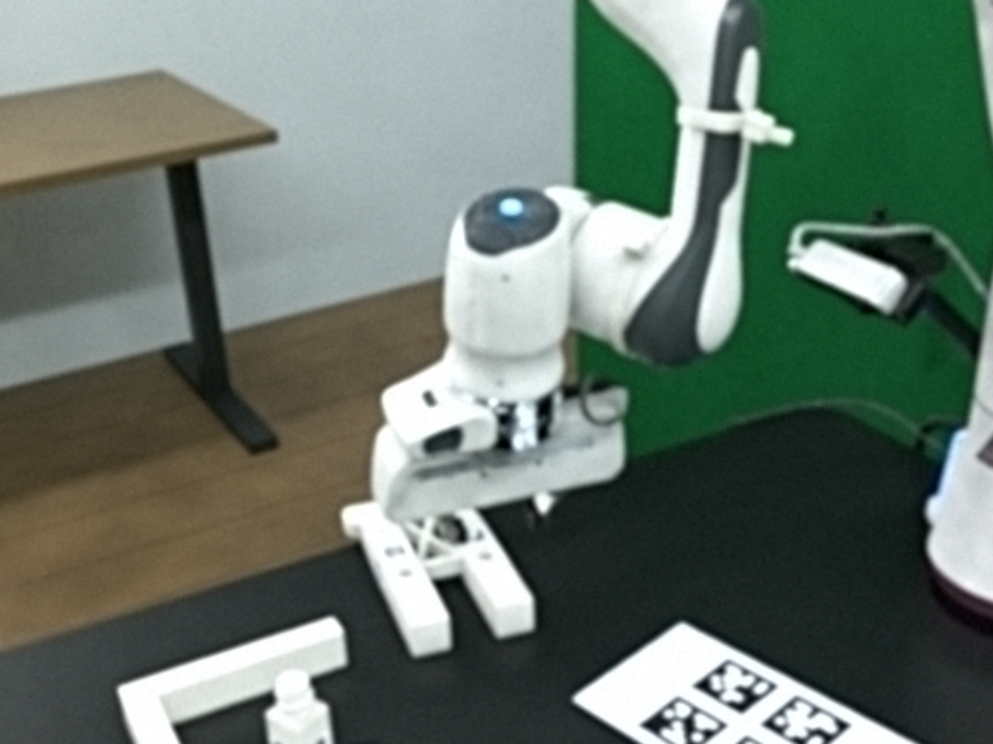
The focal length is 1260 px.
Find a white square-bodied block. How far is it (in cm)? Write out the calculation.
Location: (295, 714)
Edge pixels: (269, 735), (328, 728)
Apparent size = √((328 - 269)² + (735 - 728)²) = 59 px
Actual size ≈ 4.1 cm
Depth = focal length × actual size / apparent size = 1260 × 4.1 / 59 = 87.6 cm
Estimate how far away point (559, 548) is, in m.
1.12
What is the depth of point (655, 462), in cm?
124.5
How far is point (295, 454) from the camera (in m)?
2.85
